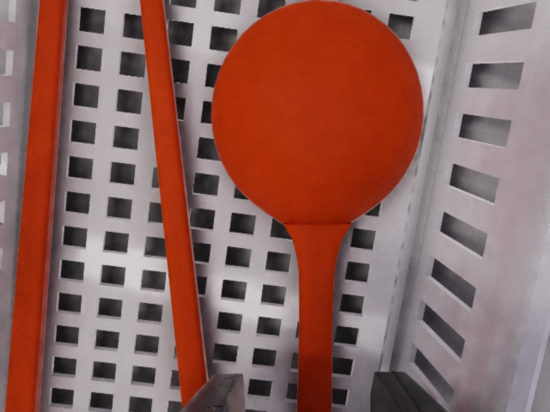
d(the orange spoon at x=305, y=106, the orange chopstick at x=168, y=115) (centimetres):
2.6
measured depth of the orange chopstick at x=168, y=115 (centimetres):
12.6
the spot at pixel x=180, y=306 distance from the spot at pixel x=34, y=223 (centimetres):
3.3
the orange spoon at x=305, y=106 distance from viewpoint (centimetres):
12.1
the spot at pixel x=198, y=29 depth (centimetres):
12.8
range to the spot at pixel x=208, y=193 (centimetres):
14.3
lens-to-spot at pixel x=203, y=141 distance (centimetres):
14.1
